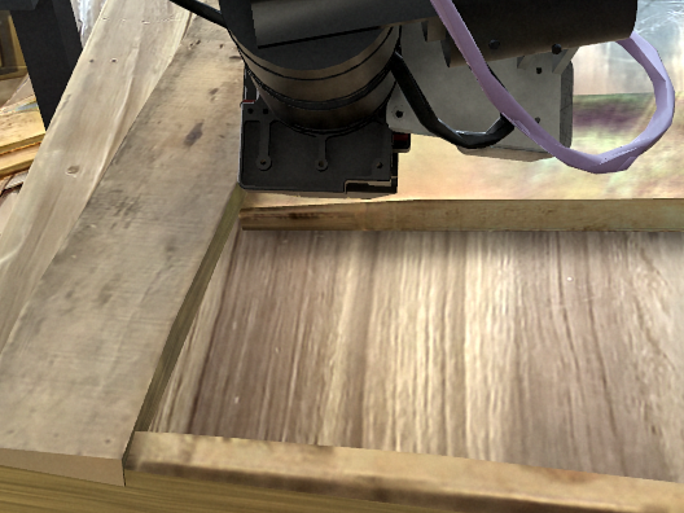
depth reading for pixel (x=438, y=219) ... 74.5 cm
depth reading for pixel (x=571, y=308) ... 69.9 cm
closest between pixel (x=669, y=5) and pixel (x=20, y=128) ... Pixel (x=669, y=5)
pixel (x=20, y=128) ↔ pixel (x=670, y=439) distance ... 148.6 cm
